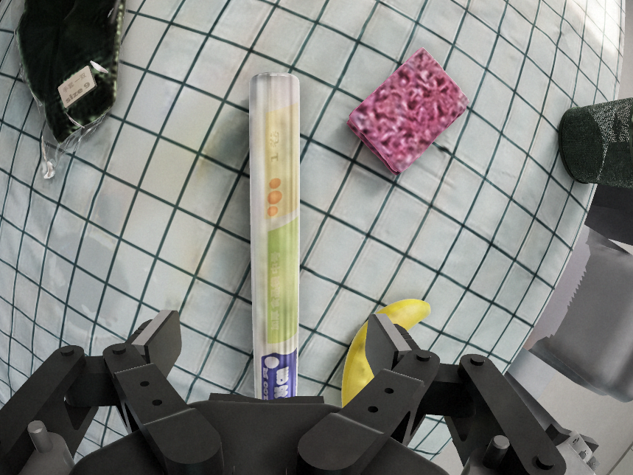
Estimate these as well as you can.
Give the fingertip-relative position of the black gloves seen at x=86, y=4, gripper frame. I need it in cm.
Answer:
left 17.1 cm, then up 23.8 cm, then forward 10.2 cm
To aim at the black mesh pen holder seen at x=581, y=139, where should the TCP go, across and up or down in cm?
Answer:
right 28.6 cm, then up 12.4 cm
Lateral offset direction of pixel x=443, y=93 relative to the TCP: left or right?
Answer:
right
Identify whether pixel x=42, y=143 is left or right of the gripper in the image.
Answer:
left
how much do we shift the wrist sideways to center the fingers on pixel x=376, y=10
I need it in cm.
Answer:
right 8.4 cm
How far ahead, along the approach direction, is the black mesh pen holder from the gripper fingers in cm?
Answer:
about 8.7 cm
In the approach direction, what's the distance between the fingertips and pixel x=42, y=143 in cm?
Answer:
about 11.8 cm
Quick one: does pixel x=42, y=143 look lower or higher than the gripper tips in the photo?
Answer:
higher
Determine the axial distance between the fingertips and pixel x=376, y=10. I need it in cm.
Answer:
about 12.2 cm
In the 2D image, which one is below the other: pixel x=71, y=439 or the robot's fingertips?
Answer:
pixel x=71, y=439
